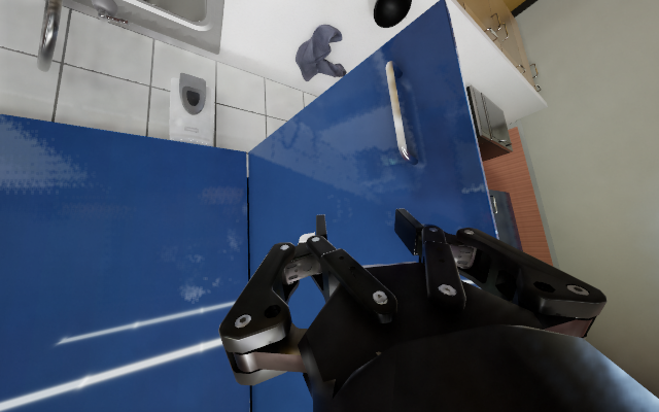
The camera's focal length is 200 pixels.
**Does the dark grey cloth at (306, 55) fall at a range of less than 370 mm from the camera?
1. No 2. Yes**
1.

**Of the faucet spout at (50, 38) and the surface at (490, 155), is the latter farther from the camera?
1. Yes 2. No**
1.

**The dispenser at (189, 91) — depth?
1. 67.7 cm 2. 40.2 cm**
1.

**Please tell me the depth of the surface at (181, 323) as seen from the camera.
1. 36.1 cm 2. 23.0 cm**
1.

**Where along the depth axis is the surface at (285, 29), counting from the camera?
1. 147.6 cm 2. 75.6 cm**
2.

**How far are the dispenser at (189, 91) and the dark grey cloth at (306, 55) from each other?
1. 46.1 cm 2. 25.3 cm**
1.

